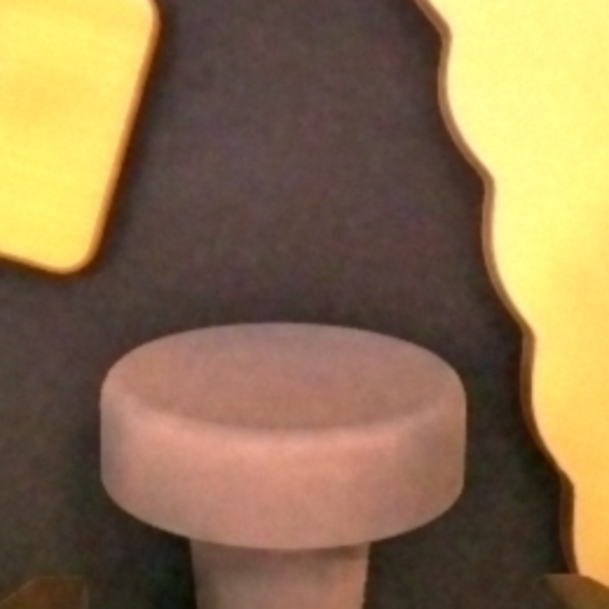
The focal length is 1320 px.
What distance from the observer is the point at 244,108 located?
13.6cm

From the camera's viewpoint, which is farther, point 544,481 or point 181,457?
point 544,481

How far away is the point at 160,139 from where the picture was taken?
0.446 feet

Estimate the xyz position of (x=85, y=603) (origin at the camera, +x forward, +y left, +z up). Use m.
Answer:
(0.103, 0.017, -0.024)

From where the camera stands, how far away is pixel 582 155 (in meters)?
0.134

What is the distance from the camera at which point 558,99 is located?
0.133 m

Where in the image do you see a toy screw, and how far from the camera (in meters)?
[286,572], 0.116 meters

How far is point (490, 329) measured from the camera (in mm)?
140

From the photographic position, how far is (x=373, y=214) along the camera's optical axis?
138 millimetres

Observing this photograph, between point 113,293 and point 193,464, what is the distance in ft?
0.116

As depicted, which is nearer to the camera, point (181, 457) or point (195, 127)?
point (181, 457)

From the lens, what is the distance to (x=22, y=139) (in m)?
0.129

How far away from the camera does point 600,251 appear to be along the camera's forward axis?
5.31 inches

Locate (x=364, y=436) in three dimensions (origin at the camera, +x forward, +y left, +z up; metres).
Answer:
(0.106, -0.005, -0.011)

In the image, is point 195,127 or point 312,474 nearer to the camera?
point 312,474

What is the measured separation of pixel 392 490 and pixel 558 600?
0.61 inches

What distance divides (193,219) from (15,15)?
0.027m

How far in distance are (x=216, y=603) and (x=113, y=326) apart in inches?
1.28
